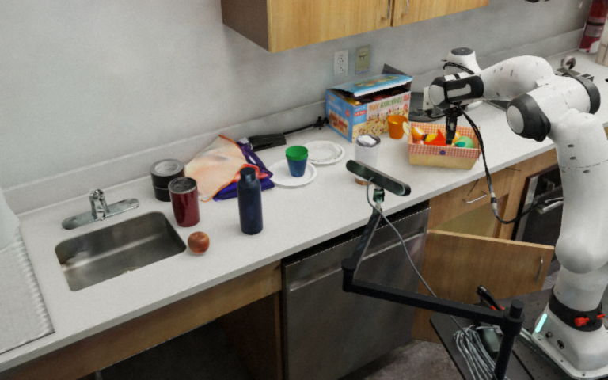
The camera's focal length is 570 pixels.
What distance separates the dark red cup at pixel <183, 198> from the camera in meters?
Approximately 1.73 meters.

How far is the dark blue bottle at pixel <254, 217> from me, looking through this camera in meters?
Approximately 1.72 meters.

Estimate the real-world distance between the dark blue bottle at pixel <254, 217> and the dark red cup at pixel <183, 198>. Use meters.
Approximately 0.23 meters.

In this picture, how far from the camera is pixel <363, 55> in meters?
Approximately 2.32 meters.

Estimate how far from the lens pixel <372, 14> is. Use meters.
Approximately 1.81 meters.

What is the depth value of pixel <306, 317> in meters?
Approximately 1.91 meters.

